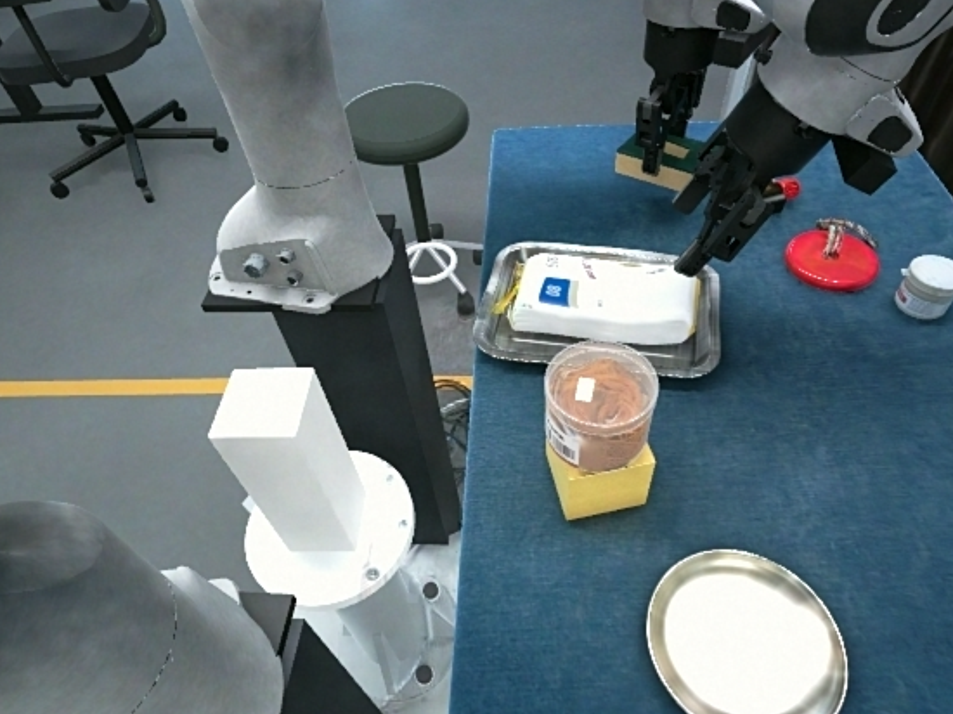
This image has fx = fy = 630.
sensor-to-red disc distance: 27.3in
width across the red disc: 3.8in
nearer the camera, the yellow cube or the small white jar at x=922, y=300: the yellow cube
